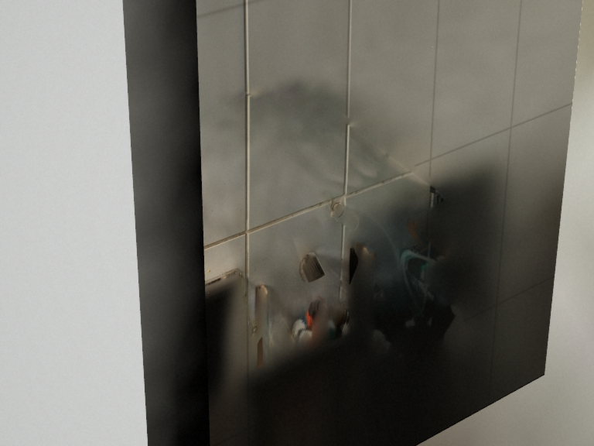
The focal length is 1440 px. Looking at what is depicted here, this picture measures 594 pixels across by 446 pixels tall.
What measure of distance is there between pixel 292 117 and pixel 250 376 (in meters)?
0.675

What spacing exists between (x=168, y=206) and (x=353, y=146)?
1.301m

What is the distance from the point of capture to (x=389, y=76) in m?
3.479

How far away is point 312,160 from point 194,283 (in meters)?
1.114

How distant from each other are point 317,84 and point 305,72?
54 mm

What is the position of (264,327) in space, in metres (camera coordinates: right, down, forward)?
(-0.078, 0.256, 3.518)

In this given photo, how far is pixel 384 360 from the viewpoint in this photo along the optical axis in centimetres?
388.5

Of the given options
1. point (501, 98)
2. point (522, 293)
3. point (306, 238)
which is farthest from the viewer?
point (522, 293)

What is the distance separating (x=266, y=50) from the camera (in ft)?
10.437

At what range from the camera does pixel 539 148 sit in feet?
13.098

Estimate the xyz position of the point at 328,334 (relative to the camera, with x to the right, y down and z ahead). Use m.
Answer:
(0.080, 0.285, 3.691)

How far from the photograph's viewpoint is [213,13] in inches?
119.77

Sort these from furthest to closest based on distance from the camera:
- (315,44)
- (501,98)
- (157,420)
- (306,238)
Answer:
1. (501,98)
2. (306,238)
3. (315,44)
4. (157,420)

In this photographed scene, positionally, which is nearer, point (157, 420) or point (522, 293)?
point (157, 420)

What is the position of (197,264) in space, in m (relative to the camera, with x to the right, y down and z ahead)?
(-0.161, 0.067, 2.330)

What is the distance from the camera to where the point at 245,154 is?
325.6 centimetres

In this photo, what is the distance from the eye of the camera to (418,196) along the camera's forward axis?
3720 millimetres

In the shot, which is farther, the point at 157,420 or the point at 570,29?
the point at 570,29

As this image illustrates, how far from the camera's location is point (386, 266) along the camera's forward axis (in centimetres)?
374.1

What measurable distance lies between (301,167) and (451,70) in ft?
1.673

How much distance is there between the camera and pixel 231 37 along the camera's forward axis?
3100 mm

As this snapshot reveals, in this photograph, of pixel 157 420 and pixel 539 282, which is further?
pixel 539 282

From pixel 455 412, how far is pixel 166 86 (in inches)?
90.03
